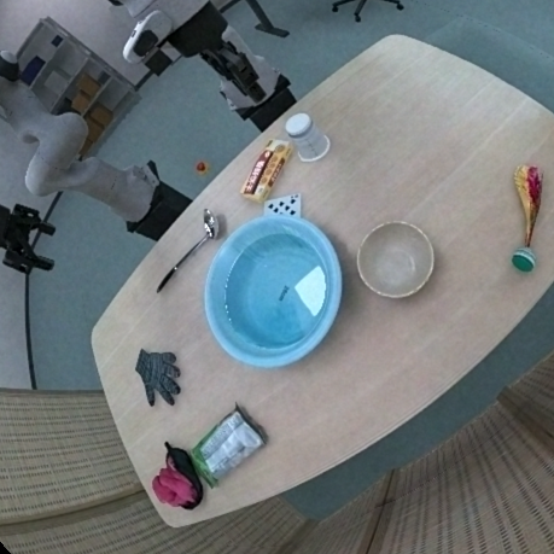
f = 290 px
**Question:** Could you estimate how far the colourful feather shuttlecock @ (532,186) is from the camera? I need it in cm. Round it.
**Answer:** 33 cm

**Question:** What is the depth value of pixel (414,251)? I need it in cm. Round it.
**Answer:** 43 cm

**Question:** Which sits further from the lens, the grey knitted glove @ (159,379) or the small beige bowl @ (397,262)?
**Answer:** The grey knitted glove

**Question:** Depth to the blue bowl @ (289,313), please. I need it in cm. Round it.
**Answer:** 47 cm

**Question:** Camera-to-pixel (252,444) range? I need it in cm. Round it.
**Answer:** 49 cm

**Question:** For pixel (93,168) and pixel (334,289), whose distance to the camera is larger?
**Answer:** Pixel (93,168)

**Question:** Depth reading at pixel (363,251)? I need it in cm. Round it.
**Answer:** 44 cm

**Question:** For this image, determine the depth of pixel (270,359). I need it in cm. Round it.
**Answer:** 44 cm

